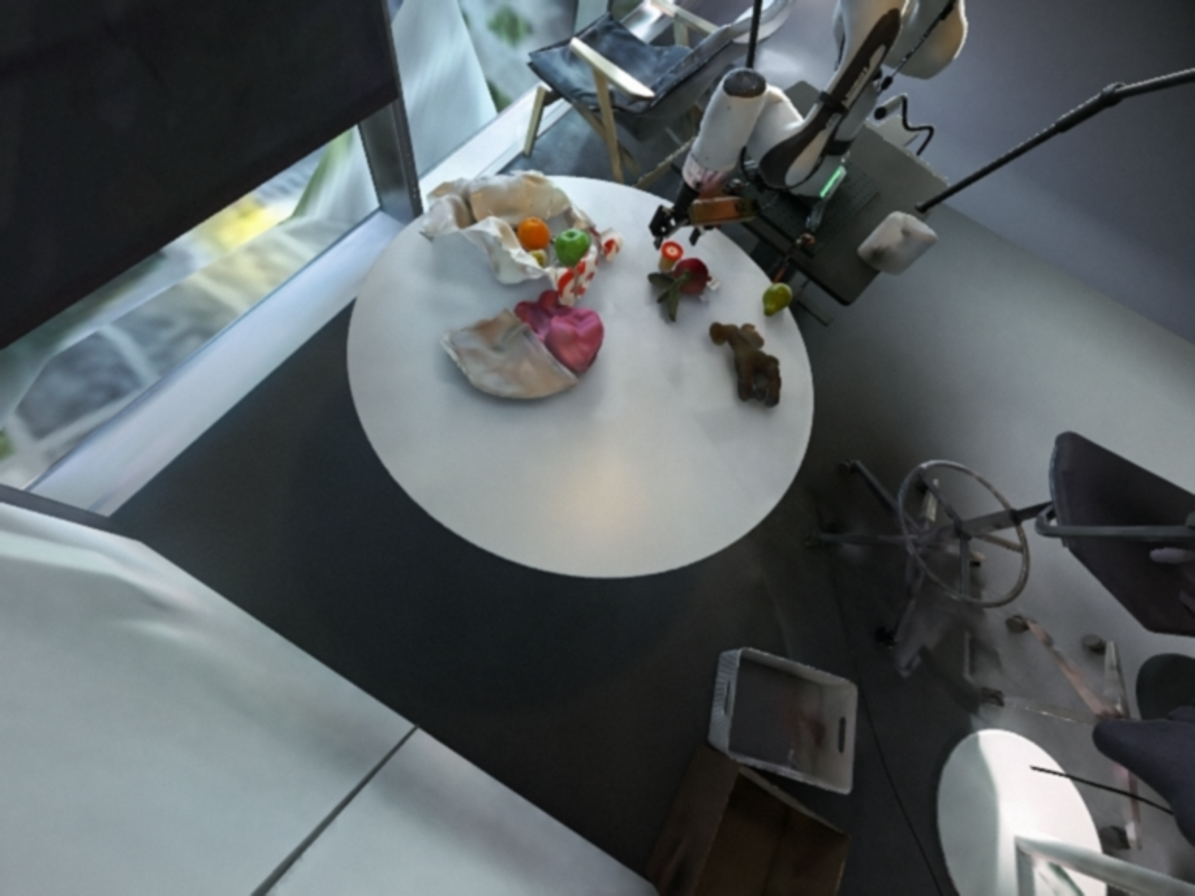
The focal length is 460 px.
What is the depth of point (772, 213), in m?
1.202
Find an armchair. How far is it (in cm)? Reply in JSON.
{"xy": [606, 47], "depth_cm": 215.1}
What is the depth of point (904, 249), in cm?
113.5
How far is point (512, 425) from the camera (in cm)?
89.6
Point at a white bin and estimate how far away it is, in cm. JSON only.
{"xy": [775, 724], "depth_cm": 149.7}
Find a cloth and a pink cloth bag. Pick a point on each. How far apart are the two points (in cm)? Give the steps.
Cloth: pixel (500, 361), depth ≈ 89.7 cm
Pink cloth bag: pixel (584, 332), depth ≈ 91.5 cm
Gap across the image ≈ 17.4 cm
Depth gap = 91.5 - 89.7 = 1.8 cm
Straight-line distance = √(gap across the image² + depth gap²) = √(17.4² + 1.8²) = 17.5 cm
